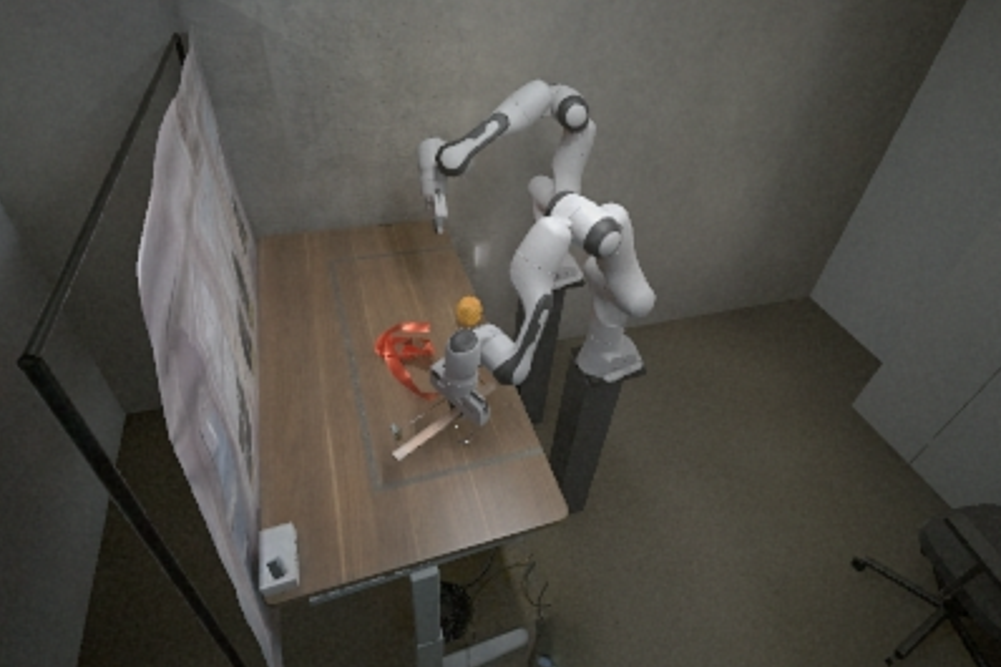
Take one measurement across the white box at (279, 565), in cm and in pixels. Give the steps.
True size: about 14.6 cm
Edge pixels: (279, 526), (279, 594)
Apparent size = 594 - 526 = 68 px
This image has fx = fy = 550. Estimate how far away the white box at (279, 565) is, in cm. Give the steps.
Depth = focal length * true size / apparent size = 550 * 14.6 / 68 = 118.1 cm
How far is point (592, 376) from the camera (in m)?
1.80
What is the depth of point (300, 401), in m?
1.61
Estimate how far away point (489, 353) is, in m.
1.36
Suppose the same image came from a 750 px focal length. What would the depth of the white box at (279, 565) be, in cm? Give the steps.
Depth = focal length * true size / apparent size = 750 * 14.6 / 68 = 161.0 cm
